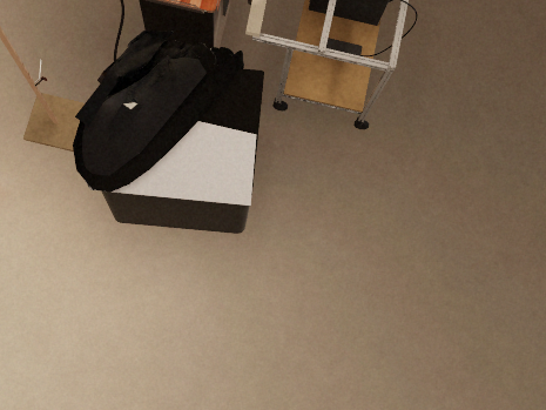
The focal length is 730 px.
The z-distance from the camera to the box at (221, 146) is 209 cm.
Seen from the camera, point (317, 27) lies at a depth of 255 cm.
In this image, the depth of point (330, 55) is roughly 214 cm.
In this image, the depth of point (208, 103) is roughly 210 cm.
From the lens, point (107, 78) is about 206 cm away.
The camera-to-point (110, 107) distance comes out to 205 cm.
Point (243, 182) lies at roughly 207 cm from the camera.
